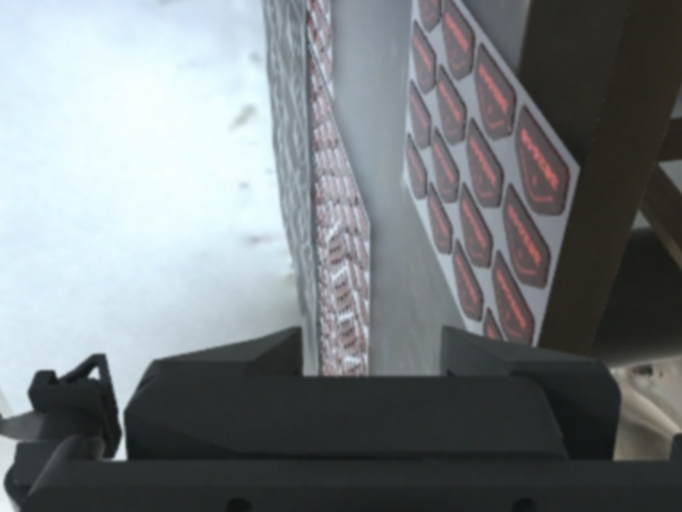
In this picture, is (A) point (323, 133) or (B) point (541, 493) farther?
(A) point (323, 133)

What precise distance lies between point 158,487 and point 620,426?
1564 mm

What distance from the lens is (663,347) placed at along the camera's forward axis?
1244 mm

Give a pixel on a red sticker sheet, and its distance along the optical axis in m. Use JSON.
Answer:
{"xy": [494, 198], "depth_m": 0.259}

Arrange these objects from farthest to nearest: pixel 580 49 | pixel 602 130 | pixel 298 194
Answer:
pixel 298 194
pixel 602 130
pixel 580 49

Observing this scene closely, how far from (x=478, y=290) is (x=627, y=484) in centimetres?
18.9

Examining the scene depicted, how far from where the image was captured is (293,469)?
0.109 metres

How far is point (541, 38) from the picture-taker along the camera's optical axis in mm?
222

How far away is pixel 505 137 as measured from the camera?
0.794 ft

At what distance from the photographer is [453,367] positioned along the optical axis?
0.186 m

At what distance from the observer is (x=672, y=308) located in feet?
3.982

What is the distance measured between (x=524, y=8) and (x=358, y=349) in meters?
0.452

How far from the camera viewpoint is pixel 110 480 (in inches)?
4.21

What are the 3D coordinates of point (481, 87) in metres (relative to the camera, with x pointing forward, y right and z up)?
(0.256, 0.048, 0.057)

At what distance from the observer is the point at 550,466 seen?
108 millimetres

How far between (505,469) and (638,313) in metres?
1.190

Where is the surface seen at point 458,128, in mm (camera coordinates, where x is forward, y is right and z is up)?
(288, 45, 49)

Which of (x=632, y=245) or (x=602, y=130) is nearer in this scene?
(x=602, y=130)
